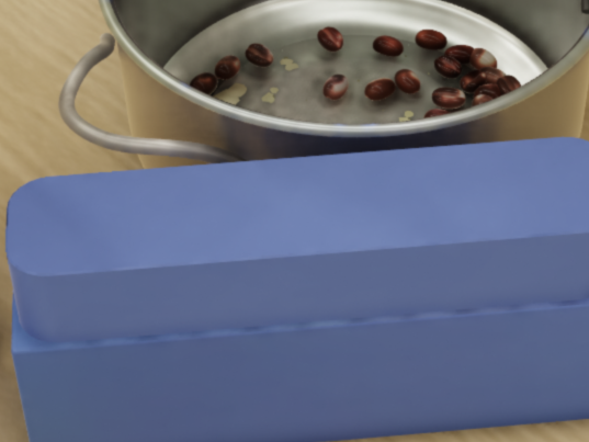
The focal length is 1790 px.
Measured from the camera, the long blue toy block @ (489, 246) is 35.2 centimeters away.
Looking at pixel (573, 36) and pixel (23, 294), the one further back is pixel (573, 36).
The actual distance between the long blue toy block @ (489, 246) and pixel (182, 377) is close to 7.0 centimeters.
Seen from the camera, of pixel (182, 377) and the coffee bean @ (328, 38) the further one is the coffee bean @ (328, 38).
